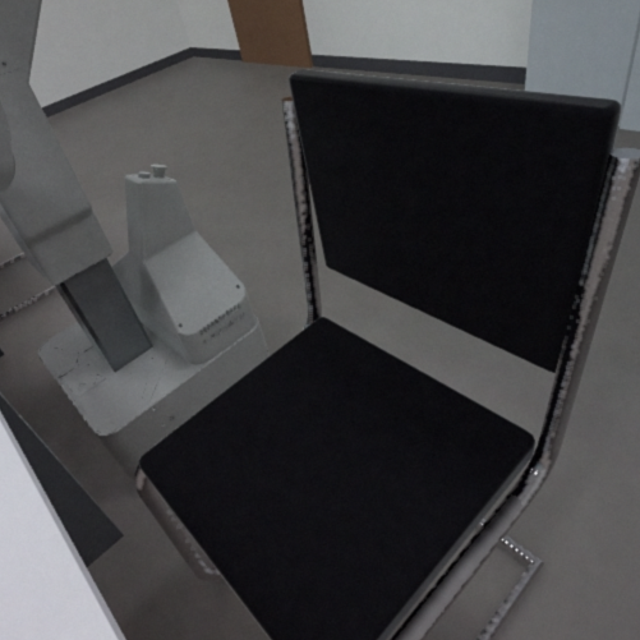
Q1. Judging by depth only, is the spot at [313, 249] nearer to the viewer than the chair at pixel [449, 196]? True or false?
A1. false

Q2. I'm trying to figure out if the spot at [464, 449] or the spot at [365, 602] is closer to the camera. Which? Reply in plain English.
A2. The spot at [365, 602] is closest.

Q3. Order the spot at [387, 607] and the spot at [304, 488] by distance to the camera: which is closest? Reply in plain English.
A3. Going with the spot at [387, 607].

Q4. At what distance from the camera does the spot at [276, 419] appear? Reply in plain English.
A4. Roughly 795 mm.

